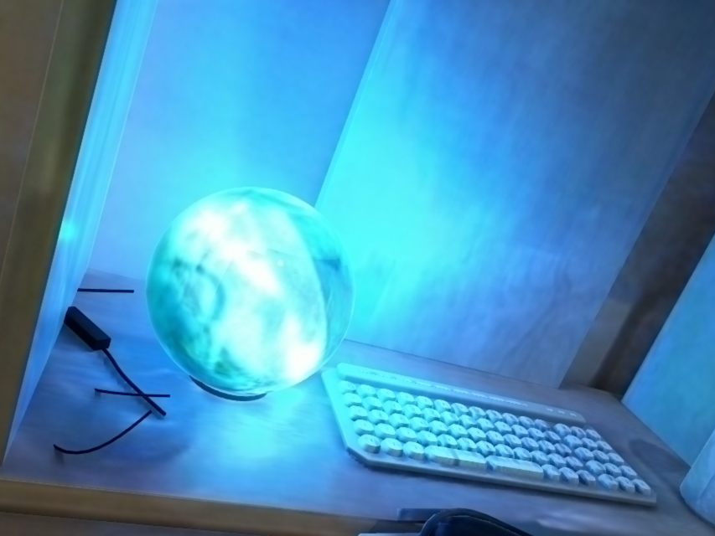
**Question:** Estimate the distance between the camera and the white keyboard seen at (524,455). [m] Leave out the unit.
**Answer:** 0.473

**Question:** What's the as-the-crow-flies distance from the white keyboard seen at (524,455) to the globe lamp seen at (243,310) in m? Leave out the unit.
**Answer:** 0.253

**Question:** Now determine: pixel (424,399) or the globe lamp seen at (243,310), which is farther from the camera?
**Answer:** pixel (424,399)

